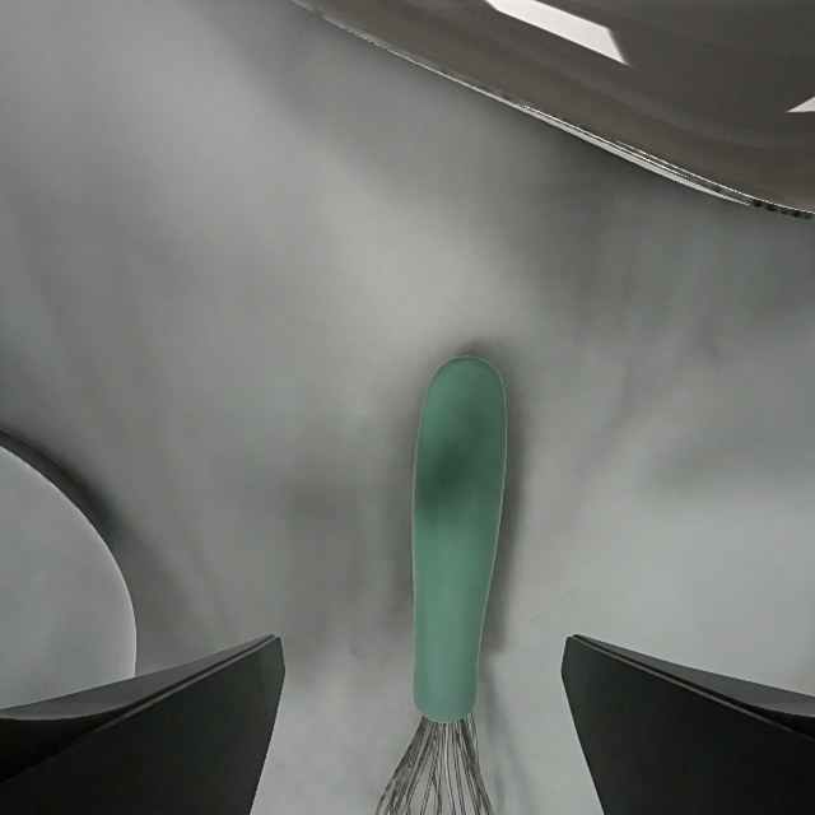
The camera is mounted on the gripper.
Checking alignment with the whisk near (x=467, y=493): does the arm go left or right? right
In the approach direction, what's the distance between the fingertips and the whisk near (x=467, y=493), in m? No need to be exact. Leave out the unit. 0.03
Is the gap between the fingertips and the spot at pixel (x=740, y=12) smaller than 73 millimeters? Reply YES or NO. NO
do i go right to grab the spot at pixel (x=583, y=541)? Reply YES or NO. YES
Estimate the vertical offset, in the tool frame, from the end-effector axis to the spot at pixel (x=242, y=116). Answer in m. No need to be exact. up 0.10
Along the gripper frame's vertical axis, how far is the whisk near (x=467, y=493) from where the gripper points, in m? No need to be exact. up 0.02
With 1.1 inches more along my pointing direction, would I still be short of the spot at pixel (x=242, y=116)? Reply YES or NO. YES
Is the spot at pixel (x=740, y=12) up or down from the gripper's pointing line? up
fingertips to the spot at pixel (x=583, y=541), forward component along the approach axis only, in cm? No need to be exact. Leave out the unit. 5
